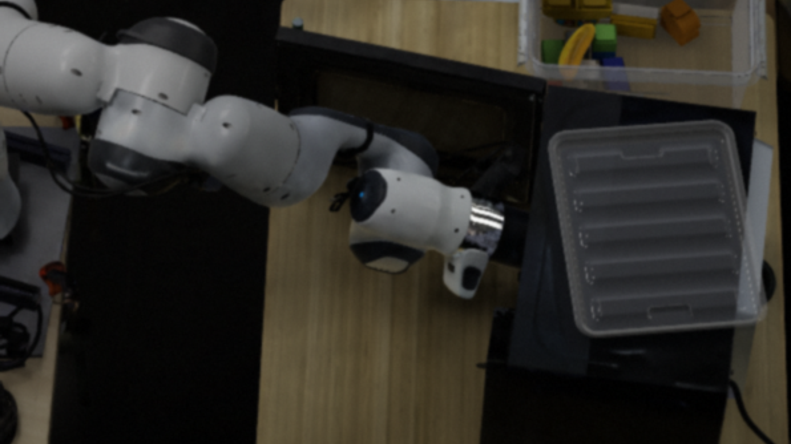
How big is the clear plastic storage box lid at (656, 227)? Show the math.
Actual size ≈ 23.8 cm
Edge pixels: (562, 243), (749, 213)
Size in the image = √((749 − 562)² + (243 − 213)²) = 189 px
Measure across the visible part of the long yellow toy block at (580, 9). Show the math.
Actual size ≈ 9.6 cm
Edge pixels: (542, 8), (612, 10)
Size in the image = √((612 − 542)² + (10 − 8)²) = 70 px
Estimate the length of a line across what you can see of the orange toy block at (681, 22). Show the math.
Actual size ≈ 6.4 cm
Edge pixels: (664, 6), (696, 37)
Size in the image = √((696 − 664)² + (37 − 6)²) = 45 px
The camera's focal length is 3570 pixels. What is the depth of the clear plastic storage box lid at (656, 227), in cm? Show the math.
Depth = focal length × actual size ÷ size in the image = 3570 × 23.8 ÷ 189 = 449.6 cm
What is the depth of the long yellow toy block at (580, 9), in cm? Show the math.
Depth = focal length × actual size ÷ size in the image = 3570 × 9.6 ÷ 70 = 489.6 cm
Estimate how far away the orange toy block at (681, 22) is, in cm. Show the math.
Depth = focal length × actual size ÷ size in the image = 3570 × 6.4 ÷ 45 = 507.7 cm
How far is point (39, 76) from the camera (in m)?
4.226
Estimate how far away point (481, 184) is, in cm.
451.7
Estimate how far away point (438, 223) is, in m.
4.401
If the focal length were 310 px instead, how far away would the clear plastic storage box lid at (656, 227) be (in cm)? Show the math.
Depth = focal length × actual size ÷ size in the image = 310 × 23.8 ÷ 189 = 39.0 cm
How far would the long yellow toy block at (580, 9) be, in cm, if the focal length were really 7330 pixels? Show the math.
Depth = focal length × actual size ÷ size in the image = 7330 × 9.6 ÷ 70 = 1005.3 cm
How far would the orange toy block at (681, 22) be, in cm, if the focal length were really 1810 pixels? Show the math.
Depth = focal length × actual size ÷ size in the image = 1810 × 6.4 ÷ 45 = 257.4 cm
